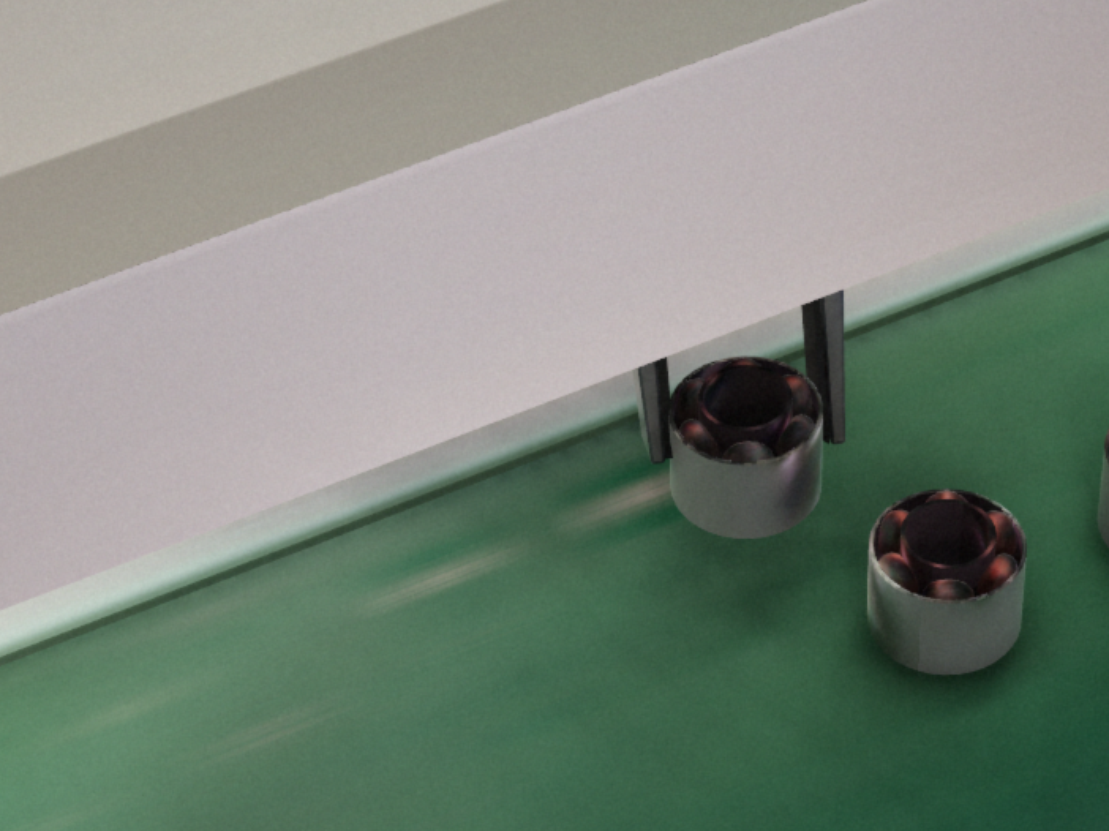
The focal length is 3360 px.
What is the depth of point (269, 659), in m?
1.009
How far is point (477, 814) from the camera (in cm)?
96.2
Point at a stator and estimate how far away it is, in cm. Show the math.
Pixel: (759, 452)
Endpoints: (745, 355), (745, 538)
Span in pixels = 538 - 355 = 183 px
True span ≈ 5.4 cm
Distance = focal length × true span / span in pixels = 3360 × 5.4 / 183 = 99.1 cm
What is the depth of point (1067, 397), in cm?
105.2
